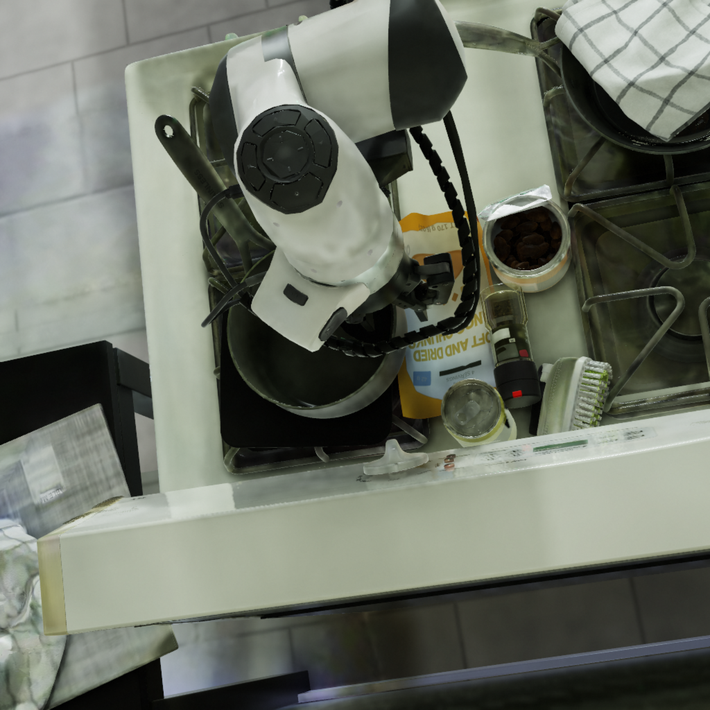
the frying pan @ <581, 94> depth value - 113.5 centimeters
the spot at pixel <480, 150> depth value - 121.4 centimeters
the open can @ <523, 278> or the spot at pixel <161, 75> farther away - The spot at pixel <161, 75>
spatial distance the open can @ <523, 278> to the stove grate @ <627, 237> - 11.2 centimeters
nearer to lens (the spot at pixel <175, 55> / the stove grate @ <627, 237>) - The stove grate @ <627, 237>
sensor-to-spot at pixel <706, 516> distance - 82.6 centimeters
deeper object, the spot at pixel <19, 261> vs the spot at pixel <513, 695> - The spot at pixel <19, 261>
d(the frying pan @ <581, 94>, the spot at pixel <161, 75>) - 48.4 centimeters
